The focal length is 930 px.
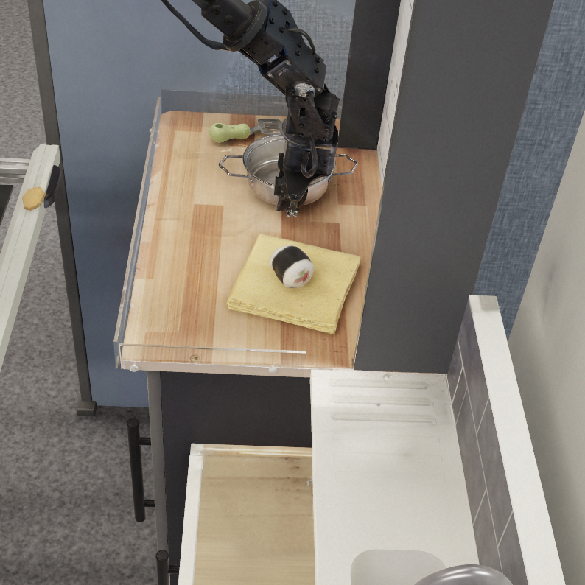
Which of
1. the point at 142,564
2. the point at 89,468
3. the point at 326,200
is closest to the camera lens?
the point at 326,200

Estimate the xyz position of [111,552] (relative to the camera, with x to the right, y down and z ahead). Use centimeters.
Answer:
(-25.9, 37.4, 133.5)

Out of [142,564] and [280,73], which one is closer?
[280,73]

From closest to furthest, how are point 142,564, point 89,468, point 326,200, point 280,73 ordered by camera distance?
point 280,73 → point 326,200 → point 142,564 → point 89,468

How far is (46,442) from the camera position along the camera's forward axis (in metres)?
1.466

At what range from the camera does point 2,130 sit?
6.779 feet

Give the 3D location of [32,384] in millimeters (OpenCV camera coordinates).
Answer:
(-432, 154, 1548)

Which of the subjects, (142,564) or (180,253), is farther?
(142,564)

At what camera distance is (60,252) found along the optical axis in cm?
178.9

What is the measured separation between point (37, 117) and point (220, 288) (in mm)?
1390

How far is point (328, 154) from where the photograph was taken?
885 millimetres

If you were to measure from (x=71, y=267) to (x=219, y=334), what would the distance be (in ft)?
1.757

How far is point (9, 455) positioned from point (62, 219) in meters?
0.424

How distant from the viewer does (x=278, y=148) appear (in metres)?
1.020

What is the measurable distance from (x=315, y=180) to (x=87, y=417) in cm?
69.4

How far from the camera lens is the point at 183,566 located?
796 millimetres

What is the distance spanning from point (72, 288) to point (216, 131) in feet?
1.359

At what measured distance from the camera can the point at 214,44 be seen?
81.2 cm

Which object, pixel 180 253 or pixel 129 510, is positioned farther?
pixel 129 510

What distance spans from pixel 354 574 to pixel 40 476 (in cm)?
84.1

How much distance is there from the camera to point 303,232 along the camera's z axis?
0.946 metres

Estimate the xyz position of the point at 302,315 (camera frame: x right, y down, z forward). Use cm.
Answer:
(0.9, 2.1, 84.7)

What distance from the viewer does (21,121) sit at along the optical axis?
6.869 feet
